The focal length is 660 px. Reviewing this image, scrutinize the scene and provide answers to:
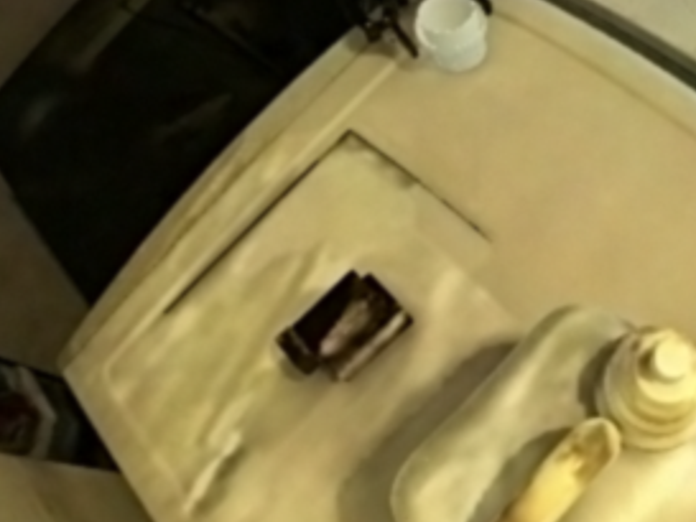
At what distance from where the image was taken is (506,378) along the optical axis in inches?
14.62

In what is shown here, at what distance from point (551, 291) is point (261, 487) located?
0.32 metres

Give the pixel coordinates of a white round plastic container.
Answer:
(452, 19)

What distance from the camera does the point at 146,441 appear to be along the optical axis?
2.097ft

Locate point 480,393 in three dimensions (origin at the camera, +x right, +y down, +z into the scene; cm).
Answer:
(7.8, 7.5, 37.7)

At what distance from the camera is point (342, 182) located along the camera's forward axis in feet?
2.21

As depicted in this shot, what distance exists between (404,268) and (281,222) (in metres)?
0.14

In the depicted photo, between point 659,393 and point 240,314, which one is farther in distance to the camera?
point 240,314

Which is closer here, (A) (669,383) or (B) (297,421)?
(A) (669,383)

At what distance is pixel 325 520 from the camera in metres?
0.55

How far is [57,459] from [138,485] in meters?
1.09

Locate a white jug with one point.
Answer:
(577, 510)

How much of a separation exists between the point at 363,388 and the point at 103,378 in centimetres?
30.1

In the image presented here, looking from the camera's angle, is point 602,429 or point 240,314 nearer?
point 602,429

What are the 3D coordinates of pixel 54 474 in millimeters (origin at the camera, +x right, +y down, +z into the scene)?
(-362, 262, 736)

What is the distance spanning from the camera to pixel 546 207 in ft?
1.94

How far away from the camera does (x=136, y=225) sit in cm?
209.8

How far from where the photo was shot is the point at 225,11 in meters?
2.35

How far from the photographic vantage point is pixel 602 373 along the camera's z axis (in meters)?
0.33

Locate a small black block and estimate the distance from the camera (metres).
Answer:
(340,345), 0.562 metres
